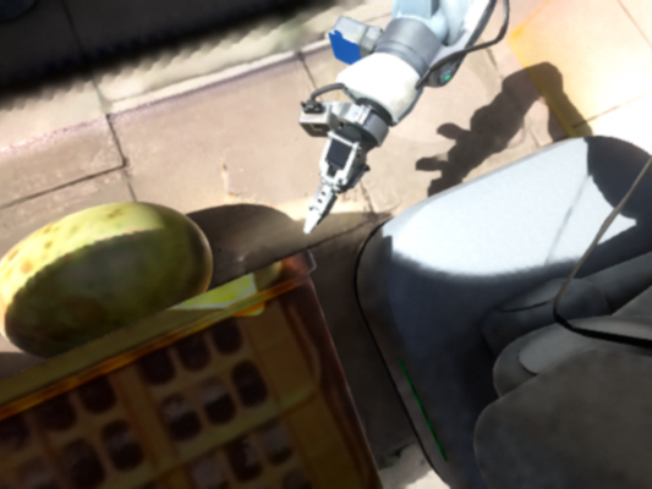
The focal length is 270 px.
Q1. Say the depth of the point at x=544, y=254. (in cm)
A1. 40.8

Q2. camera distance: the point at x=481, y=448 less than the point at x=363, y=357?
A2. yes

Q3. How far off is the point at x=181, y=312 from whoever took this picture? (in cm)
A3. 23.6

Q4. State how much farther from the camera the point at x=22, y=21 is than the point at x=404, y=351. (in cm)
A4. 26.1

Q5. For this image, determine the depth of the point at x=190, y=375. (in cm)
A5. 24.3

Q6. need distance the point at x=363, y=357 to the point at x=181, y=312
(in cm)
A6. 48.4

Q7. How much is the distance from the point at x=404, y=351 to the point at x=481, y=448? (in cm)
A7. 21.2

